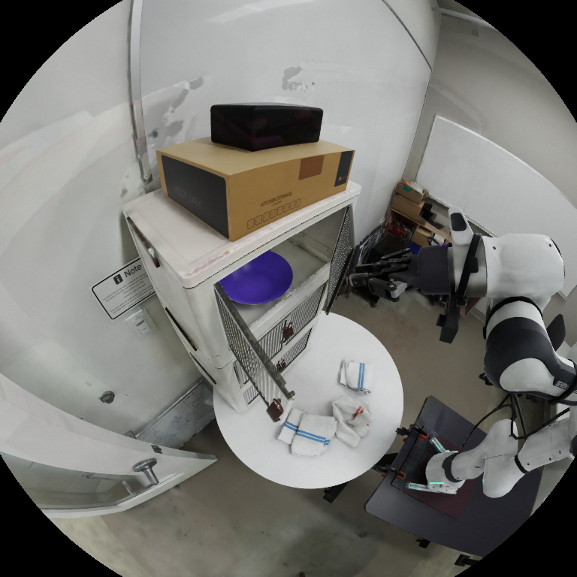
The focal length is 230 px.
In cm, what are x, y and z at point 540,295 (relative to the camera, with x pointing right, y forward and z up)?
(34.3, 17.4, -1.0)

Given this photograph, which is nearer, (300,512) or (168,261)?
(168,261)

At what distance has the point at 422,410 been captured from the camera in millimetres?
813

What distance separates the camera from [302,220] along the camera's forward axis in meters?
0.382

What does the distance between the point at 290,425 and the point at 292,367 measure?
28.3cm

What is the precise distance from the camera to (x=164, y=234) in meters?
0.308

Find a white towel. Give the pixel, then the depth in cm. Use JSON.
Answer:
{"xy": [346, 410], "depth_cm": 83.8}

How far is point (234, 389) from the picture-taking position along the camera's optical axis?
1.980ft

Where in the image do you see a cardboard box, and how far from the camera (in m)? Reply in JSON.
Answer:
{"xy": [234, 174], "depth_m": 0.235}

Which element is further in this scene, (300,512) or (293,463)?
(300,512)

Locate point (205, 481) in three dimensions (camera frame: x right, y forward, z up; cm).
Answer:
(-56.7, 110.1, -131.5)

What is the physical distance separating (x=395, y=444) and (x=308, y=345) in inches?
48.99

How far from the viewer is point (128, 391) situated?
670 mm

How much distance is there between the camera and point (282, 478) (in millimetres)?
685

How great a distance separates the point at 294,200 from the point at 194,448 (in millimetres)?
1701

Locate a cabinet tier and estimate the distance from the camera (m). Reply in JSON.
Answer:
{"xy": [233, 324], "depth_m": 0.322}

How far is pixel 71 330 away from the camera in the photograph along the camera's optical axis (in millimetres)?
395

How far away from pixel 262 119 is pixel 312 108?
0.127 meters

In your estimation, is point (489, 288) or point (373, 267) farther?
point (373, 267)

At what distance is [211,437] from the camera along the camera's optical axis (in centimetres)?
133.3
